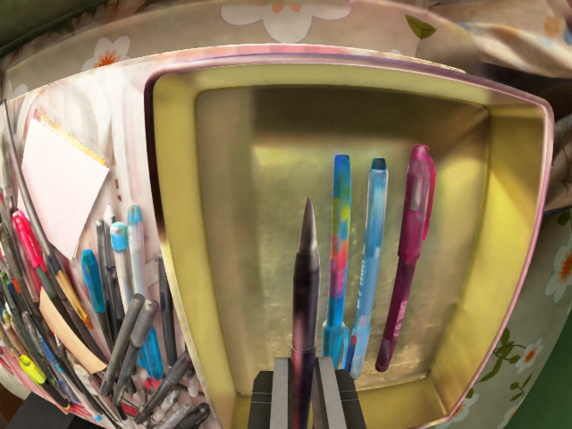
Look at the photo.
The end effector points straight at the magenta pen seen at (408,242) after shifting 0.055 m right and 0.038 m up.
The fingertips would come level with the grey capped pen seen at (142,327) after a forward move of 0.048 m.
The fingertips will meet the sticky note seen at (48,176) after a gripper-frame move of 0.163 m left, 0.075 m up and 0.063 m forward.
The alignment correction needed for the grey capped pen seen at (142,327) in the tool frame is 0.094 m left and 0.019 m down.
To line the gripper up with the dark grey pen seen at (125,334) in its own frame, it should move 0.112 m left and 0.030 m down.
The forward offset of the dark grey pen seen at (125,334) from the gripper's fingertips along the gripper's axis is 0.050 m.
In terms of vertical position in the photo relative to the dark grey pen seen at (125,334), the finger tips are further down.
